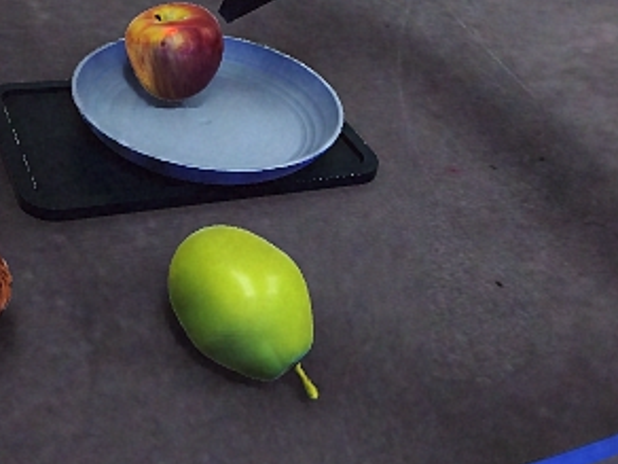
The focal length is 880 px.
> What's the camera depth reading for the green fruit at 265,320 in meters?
About 0.44 metres
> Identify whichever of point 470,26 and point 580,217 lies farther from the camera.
Point 470,26
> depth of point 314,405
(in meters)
About 0.47 metres
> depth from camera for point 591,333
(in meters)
About 0.57 metres
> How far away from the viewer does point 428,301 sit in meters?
About 0.56 metres
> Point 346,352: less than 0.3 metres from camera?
No
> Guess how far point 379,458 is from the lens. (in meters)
About 0.45 metres
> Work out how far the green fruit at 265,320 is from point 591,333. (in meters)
About 0.24 metres
